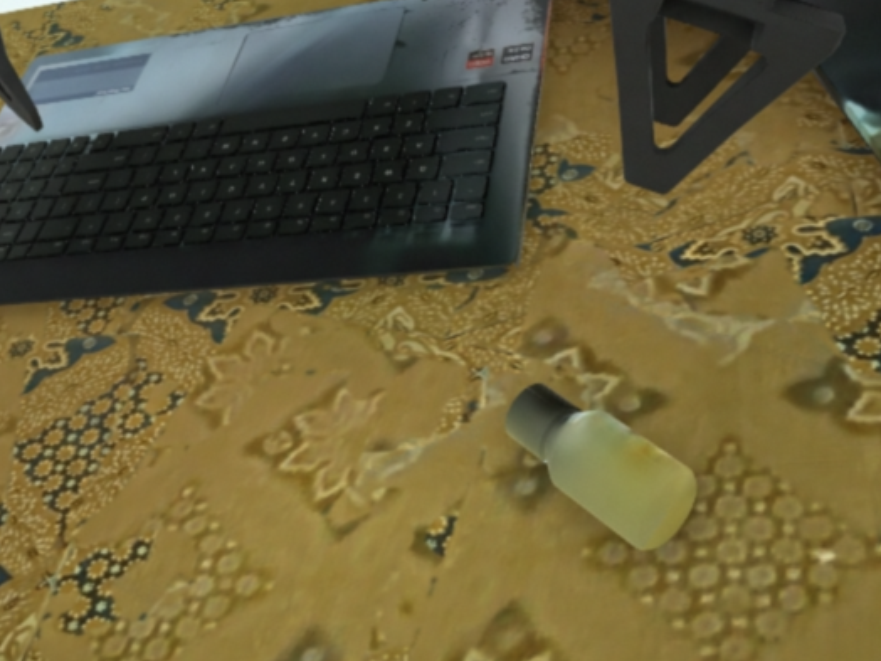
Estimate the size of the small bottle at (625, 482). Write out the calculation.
Real size ≈ 5.5 cm
Edges: (548, 430), (684, 522)
Size in pixels = √((684 - 548)² + (522 - 430)²) = 164 px
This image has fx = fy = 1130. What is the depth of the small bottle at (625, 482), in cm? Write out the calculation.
Depth = focal length · real size / size in pixels = 1130 · 5.5 / 164 = 37.9 cm
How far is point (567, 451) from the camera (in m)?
0.40
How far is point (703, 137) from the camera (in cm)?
35.0
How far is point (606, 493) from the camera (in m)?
0.38
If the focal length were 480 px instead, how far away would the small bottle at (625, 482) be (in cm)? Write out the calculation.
Depth = focal length · real size / size in pixels = 480 · 5.5 / 164 = 16.1 cm
